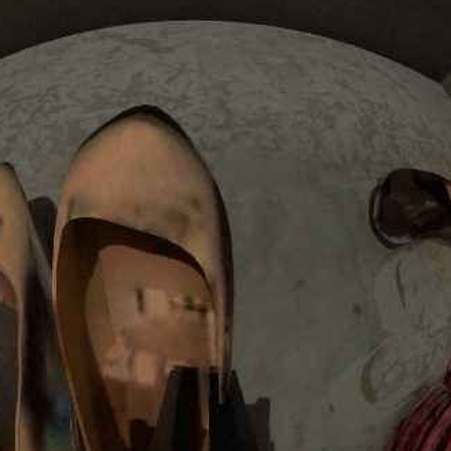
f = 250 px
**Does reaching the dark brown shoe near (428,209) mean moving the hand left or right?**
right

**How far past the fingertips, in the pointing direction, is the dark brown shoe near (428,209)? Report lengths in cm. Number only.**
7.7

